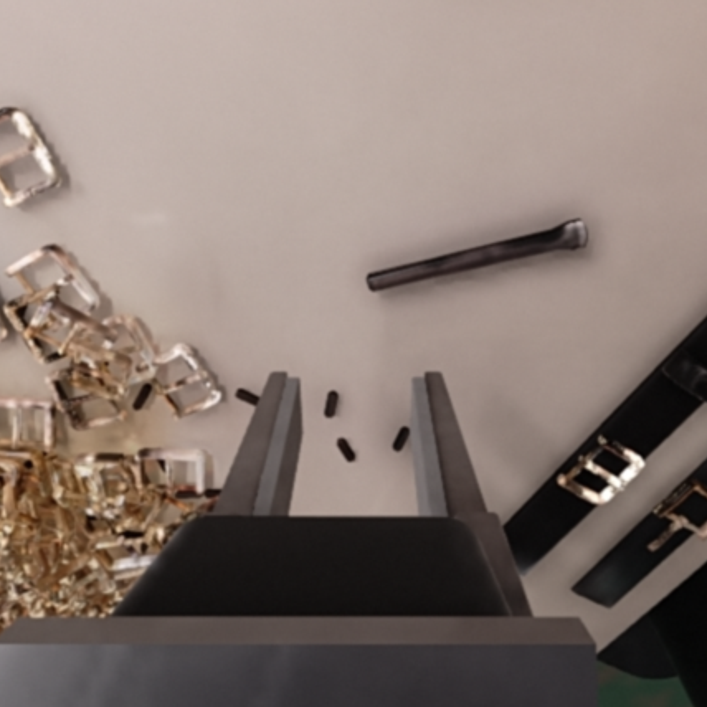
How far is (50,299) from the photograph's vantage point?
160mm

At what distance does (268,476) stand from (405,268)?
77 mm

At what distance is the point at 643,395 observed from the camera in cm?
17.8

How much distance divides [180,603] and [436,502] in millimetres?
72

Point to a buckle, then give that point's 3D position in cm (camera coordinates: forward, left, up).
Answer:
(37, 146), at (14.3, 8.7, 5.8)

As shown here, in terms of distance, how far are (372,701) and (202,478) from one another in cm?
18.5

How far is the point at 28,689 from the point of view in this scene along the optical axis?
1.07 inches

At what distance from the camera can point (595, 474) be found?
19.6cm

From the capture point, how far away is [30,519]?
19.3 centimetres

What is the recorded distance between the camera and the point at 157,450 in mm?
197

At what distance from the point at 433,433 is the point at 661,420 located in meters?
0.110

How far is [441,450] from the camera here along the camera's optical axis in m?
0.110

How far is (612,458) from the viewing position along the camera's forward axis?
19.2 centimetres

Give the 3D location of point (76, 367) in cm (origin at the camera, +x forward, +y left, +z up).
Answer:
(17.5, 8.6, -0.2)

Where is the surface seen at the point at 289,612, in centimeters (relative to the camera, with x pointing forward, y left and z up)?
(3.2, 0.3, -1.3)
